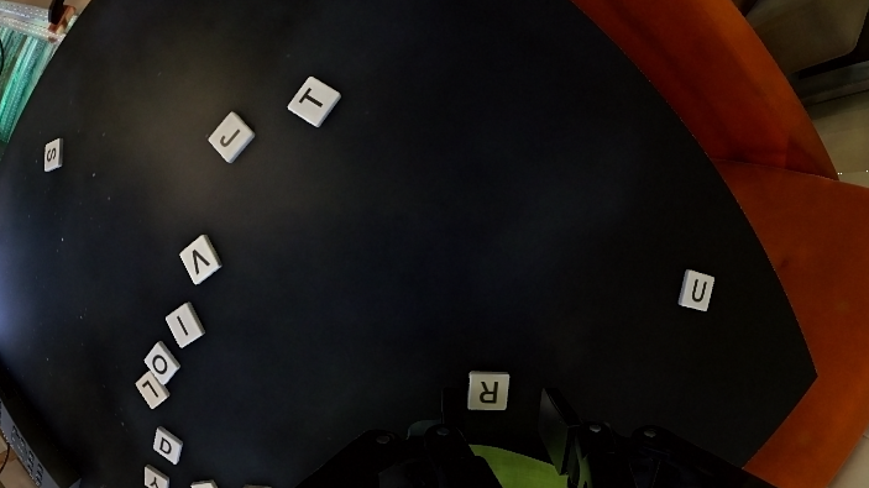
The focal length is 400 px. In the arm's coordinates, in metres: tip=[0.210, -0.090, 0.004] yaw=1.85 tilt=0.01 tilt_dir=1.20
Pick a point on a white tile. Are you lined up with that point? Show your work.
White tile: at (482, 395)
Spot straight below the gripper: (494, 393)
Error right in the image ≈ -0.006 m
Error up in the image ≈ -0.002 m
Image right, in the arm's axes = (cos(yaw), sin(yaw)) = (cos(1.85), sin(1.85)) = (-0.276, 0.961)
Image up, in the arm's axes = (-sin(yaw), cos(yaw)) = (-0.961, -0.276)
Move = error right × image right + error up × image up = -0.006 × (-0.276, 0.961) + (-0.002) × (-0.961, -0.276) = (0.004, -0.005) m
New position = tip + move = (0.210, -0.090) + (0.004, -0.005) = (0.214, -0.095) m
Distance to move = √(0.004² + (-0.005)²) = 0.006 m
Lined up (within 0.02 m)? 0.006 < 0.02, so yes
